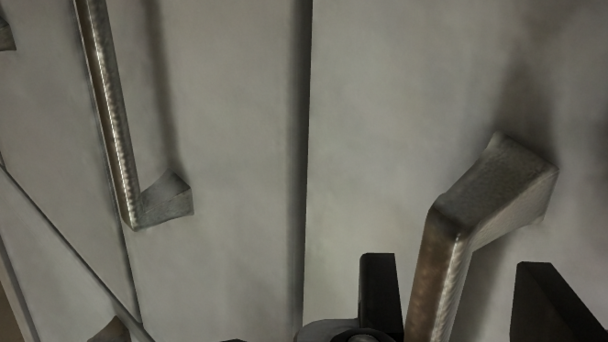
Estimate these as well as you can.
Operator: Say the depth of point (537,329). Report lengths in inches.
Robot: 6.0 in
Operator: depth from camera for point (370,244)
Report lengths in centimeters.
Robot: 25.7 cm
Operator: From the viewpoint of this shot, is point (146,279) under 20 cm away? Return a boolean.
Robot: false
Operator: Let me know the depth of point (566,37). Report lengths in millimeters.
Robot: 160 mm
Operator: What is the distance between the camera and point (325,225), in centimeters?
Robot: 27.5 cm
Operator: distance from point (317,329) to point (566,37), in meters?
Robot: 0.080 m
